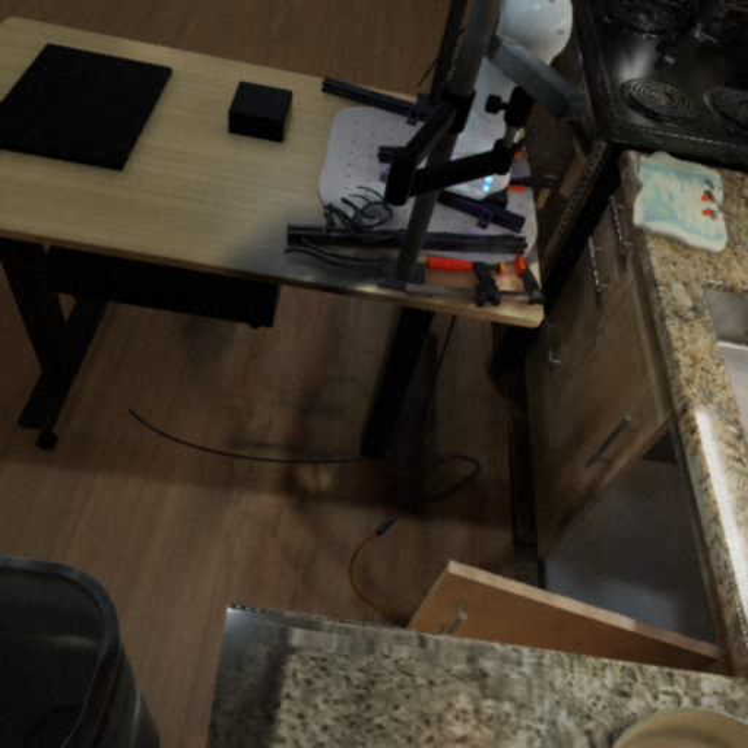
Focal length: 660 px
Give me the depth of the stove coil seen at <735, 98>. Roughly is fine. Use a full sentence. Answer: The image puts the stove coil seen at <735, 98> at a depth of 1.6 m.
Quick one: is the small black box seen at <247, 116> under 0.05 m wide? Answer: no
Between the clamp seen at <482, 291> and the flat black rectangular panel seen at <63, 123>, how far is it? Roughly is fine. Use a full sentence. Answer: The segment joining the flat black rectangular panel seen at <63, 123> and the clamp seen at <482, 291> has a length of 0.9 m.
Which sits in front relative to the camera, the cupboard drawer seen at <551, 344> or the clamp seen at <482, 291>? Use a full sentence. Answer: For the cupboard drawer seen at <551, 344> versus the clamp seen at <482, 291>, closer to the camera is the clamp.
